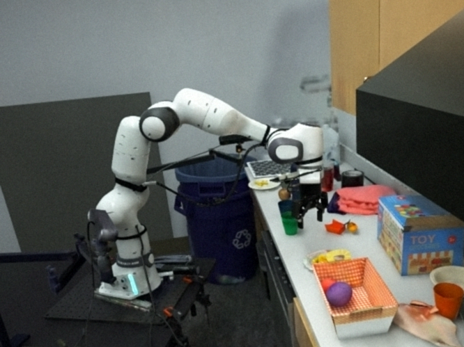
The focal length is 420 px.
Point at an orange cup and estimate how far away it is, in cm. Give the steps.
Location: (447, 309)
Endpoints: (440, 314), (451, 283)
Apparent span = √((451 − 440)² + (314 − 283)²) = 33 px
Actual span ≈ 9.4 cm
Distance from the camera = focal length × actual span ÷ apparent span = 420 × 9.4 ÷ 33 = 119.6 cm
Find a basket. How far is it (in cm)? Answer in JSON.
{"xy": [384, 309], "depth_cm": 108.2}
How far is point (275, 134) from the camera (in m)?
1.38
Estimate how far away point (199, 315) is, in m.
2.75
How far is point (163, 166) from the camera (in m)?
1.87
